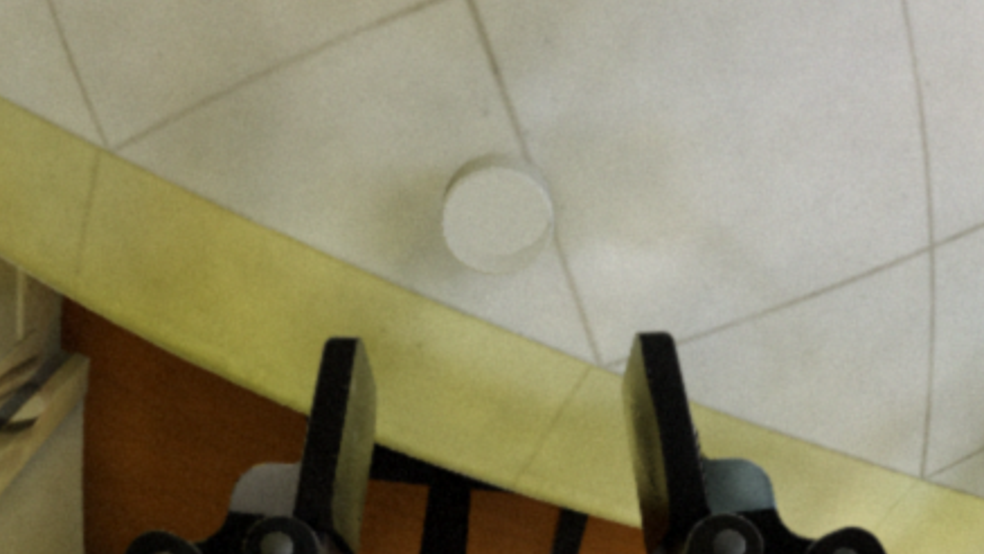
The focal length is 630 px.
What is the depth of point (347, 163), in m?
0.152
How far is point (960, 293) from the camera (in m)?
0.167
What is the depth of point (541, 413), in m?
0.180
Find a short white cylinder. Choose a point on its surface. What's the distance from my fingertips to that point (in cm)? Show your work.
Where the fingertips would meet: at (499, 350), depth ≈ 12.4 cm
Short white cylinder: at (473, 224), depth ≈ 14.4 cm
Ahead = object depth - fingertip depth = 14.4 - 12.4 = 2.0 cm
Right of the fingertips ≈ -0.6 cm
Down from the fingertips ≈ -2.5 cm
Distance = sqrt(ahead^2 + right^2 + down^2) = sqrt(2.0^2 + (-0.6)^2 + (-2.5)^2) = 3.3 cm
